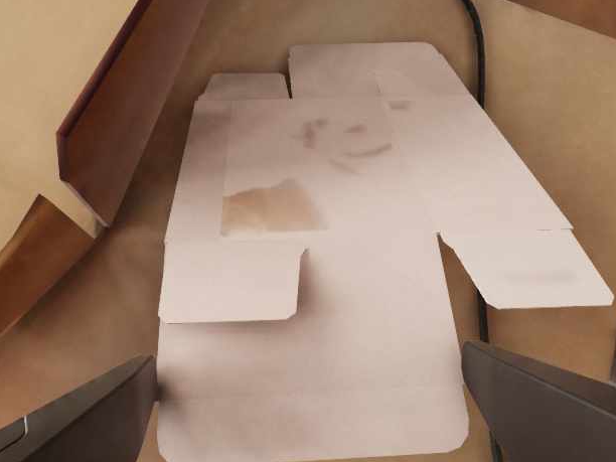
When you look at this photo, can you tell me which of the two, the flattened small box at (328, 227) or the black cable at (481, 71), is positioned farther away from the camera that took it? The black cable is deeper.
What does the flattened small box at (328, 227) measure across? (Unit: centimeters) Close to 12.2 cm.
